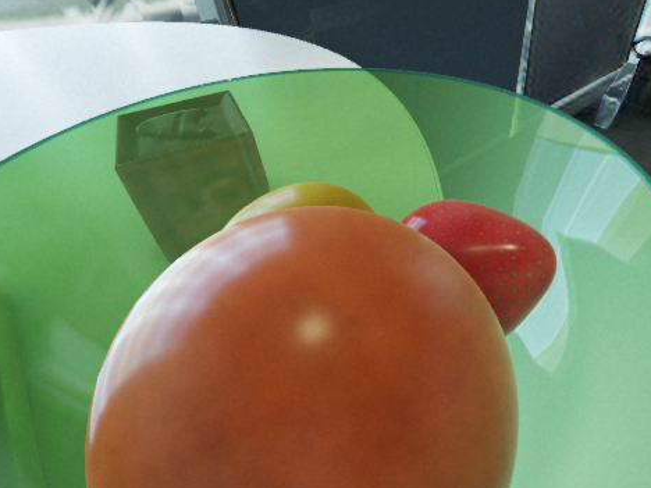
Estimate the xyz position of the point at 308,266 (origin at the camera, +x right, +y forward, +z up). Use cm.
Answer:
(-0.2, 5.2, -0.3)

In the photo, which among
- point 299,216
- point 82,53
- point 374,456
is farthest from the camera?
point 82,53

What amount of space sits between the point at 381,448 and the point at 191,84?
0.41 meters

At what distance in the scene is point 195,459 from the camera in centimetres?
4.5

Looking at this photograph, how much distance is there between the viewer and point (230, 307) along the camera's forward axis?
50 mm

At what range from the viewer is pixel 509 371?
0.06m

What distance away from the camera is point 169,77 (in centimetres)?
41.4

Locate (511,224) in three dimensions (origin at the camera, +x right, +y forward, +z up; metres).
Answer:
(0.048, 0.094, 0.005)

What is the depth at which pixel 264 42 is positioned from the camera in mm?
471

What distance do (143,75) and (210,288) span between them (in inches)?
17.35

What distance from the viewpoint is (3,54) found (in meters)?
0.54

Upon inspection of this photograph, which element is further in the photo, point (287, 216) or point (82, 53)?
point (82, 53)

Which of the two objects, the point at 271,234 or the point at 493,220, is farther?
the point at 493,220

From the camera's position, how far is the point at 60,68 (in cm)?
47.2

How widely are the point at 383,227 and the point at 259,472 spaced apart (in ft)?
0.12

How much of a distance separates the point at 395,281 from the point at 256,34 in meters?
0.53

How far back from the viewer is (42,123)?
1.187ft
